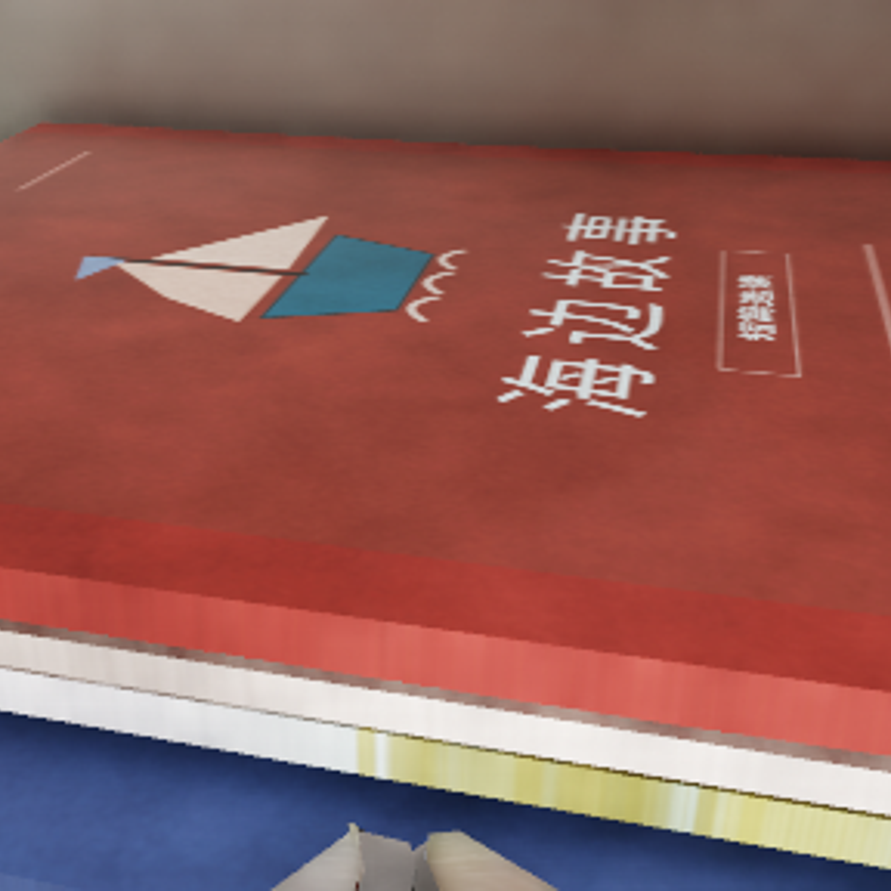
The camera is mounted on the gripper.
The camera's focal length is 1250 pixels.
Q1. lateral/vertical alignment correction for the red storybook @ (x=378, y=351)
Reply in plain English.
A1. Depth aside, aligning with the red storybook @ (x=378, y=351) needs a move of 2 mm left and 3 mm up.

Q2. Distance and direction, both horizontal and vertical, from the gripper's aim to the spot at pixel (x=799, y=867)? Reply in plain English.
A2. The alignment correction needed for the spot at pixel (x=799, y=867) in the gripper's frame is 35 mm right and 15 mm down.

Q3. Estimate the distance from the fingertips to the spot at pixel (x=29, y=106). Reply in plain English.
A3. Measured from the fingertips, the spot at pixel (x=29, y=106) is 221 mm away.

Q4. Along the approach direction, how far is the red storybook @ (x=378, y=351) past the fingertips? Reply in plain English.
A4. The red storybook @ (x=378, y=351) lies ahead of the gripper tips, along the gripper axis, by 75 mm.

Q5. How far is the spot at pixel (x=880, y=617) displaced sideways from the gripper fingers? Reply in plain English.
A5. Lining my fingers up with the spot at pixel (x=880, y=617) takes a sideways move of 41 mm right.

